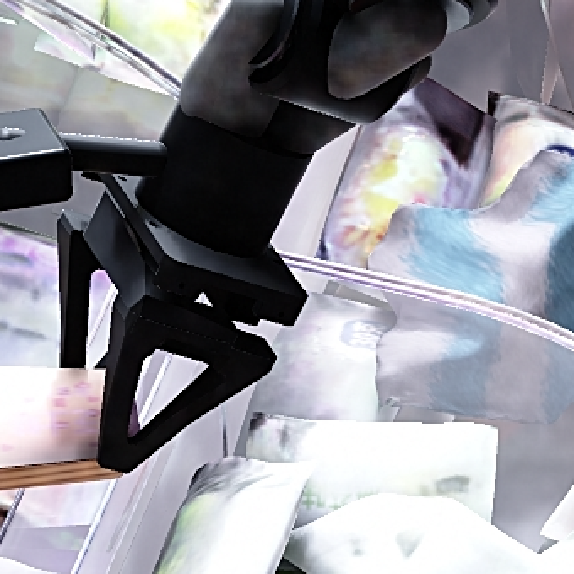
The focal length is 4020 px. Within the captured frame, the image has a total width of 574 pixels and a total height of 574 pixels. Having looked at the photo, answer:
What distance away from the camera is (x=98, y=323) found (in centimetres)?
170.6

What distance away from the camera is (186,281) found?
1.53 m

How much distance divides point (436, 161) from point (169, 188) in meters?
0.56

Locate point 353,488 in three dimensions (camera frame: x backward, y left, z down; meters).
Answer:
(-1.868, -0.031, 0.094)

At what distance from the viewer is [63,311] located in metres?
1.62

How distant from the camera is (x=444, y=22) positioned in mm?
1477

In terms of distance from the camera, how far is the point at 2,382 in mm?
1616

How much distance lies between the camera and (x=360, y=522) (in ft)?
6.08

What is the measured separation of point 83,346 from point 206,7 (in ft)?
0.85

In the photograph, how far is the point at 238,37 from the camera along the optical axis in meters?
1.51

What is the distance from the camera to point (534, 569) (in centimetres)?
183.8

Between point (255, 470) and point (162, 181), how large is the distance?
0.35 metres

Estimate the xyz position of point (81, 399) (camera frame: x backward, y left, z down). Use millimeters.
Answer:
(-1614, 82, 45)

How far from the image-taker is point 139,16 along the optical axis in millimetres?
1818

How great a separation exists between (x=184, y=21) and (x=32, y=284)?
0.14 meters

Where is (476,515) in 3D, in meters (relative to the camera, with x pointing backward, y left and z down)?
(-1.853, -0.088, 0.106)
